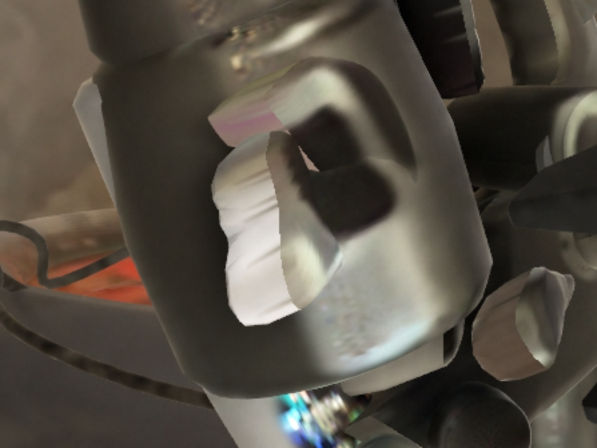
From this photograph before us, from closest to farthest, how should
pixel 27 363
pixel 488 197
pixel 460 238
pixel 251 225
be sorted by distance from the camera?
1. pixel 251 225
2. pixel 460 238
3. pixel 488 197
4. pixel 27 363

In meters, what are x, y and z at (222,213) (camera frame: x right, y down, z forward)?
(-0.011, -0.002, 0.319)

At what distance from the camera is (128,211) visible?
34.1 cm

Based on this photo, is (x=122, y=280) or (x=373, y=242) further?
(x=122, y=280)

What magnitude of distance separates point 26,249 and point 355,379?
106.1cm

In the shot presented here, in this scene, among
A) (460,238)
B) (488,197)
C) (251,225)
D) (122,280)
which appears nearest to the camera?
(251,225)

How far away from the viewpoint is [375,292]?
0.331 meters

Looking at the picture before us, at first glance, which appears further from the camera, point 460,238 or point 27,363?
point 27,363

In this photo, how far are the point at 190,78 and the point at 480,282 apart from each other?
57 mm

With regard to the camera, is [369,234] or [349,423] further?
[349,423]

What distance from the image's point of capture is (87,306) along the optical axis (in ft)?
3.497

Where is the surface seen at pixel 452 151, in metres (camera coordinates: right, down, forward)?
(0.024, -0.011, 0.343)

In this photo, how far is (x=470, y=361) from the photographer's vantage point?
0.364m

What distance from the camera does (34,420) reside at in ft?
3.440

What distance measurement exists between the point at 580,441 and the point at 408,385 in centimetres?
5.0

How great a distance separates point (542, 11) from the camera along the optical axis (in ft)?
1.307

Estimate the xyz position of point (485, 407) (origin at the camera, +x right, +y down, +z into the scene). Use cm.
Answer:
(3.0, 2.9, 35.5)

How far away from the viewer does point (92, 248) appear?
1.469 m

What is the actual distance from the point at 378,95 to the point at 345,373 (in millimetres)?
43

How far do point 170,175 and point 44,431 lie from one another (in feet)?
2.390

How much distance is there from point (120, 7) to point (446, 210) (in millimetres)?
58

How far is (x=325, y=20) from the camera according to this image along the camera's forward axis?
328 millimetres

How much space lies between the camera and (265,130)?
0.322 m
